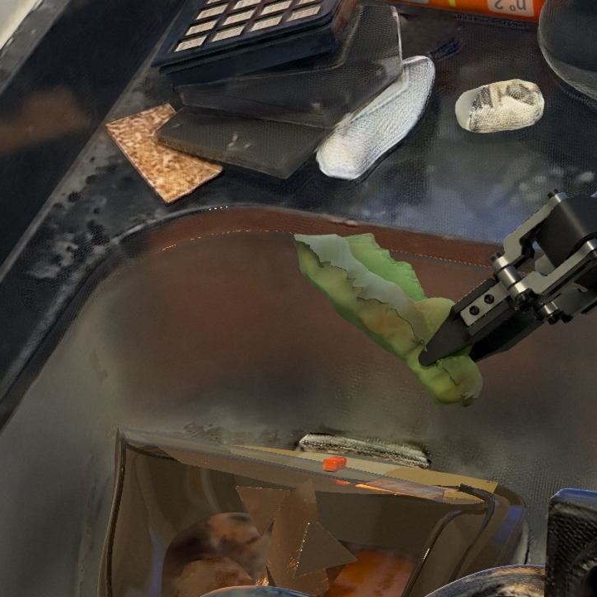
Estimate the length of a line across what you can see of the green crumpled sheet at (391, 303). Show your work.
True size ≈ 12.1 cm
Opposite edges: (320, 235), (481, 389)
Apparent size = √((481 − 320)² + (389 − 235)²) = 223 px
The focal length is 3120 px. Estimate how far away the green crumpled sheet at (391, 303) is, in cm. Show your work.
Distance from the camera = focal length × true size / apparent size = 3120 × 12.1 / 223 = 169.3 cm
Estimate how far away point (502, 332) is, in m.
1.68
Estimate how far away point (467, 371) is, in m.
1.65
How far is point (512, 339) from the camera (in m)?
1.68
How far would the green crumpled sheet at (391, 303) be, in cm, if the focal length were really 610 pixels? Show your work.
Distance from the camera = focal length × true size / apparent size = 610 × 12.1 / 223 = 33.1 cm
